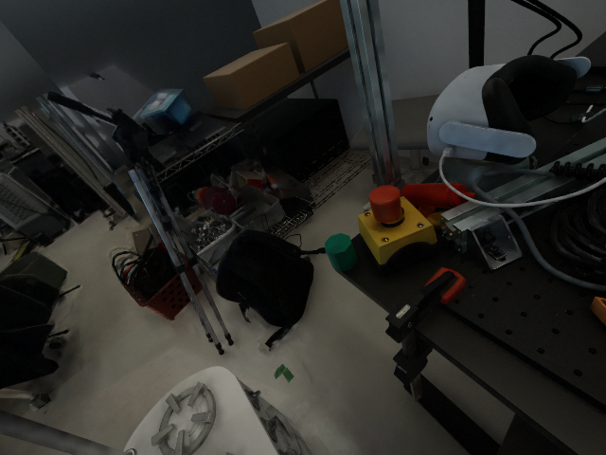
Prompt: Verify: the headset at column 460, row 120 has smaller depth from the camera than the coiled black cable at column 597, row 271.
A) Yes
B) No
Response: B

Prompt: Is the yellow emergency stop box at column 409, row 232 in excess of 20 cm from the lens?
A) No
B) Yes
Response: B

Prompt: Which is nearer to us in this shot, the point at column 450, row 313 or the point at column 356, row 139?
A) the point at column 450, row 313
B) the point at column 356, row 139
Response: A

